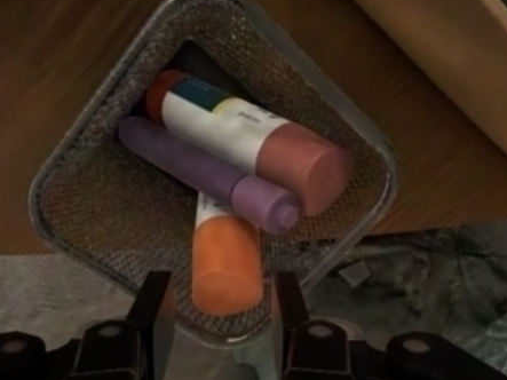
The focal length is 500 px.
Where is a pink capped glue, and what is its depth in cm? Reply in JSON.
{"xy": [212, 112], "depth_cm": 20.3}
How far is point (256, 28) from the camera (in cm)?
14.2
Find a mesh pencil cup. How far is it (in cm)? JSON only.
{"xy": [151, 33], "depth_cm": 13.8}
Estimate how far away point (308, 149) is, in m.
0.172
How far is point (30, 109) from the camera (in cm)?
24.4
